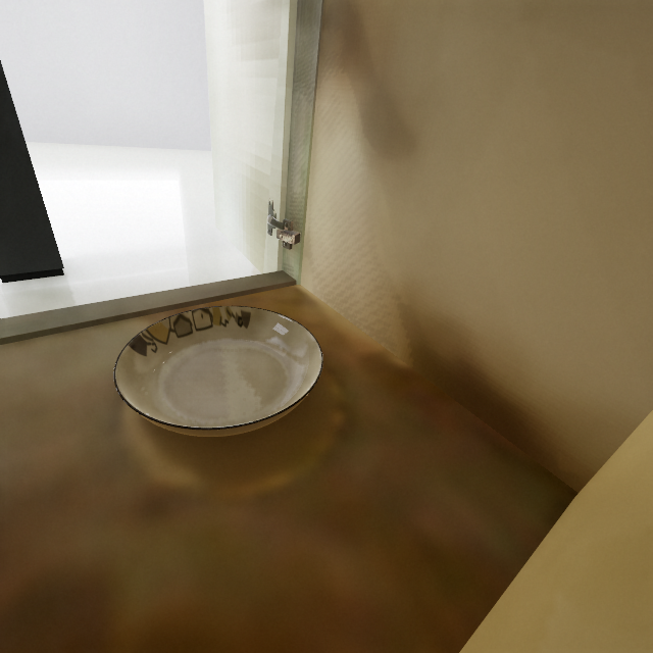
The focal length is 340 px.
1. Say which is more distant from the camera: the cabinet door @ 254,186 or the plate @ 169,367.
the cabinet door
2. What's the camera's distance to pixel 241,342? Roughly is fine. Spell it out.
forty-two centimetres
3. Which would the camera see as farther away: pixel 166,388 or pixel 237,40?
pixel 237,40
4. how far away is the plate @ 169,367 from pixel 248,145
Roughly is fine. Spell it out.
forty-five centimetres
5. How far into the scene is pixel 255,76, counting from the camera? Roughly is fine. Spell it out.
fifty-four centimetres
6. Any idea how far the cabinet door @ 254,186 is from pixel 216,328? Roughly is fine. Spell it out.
thirty-three centimetres
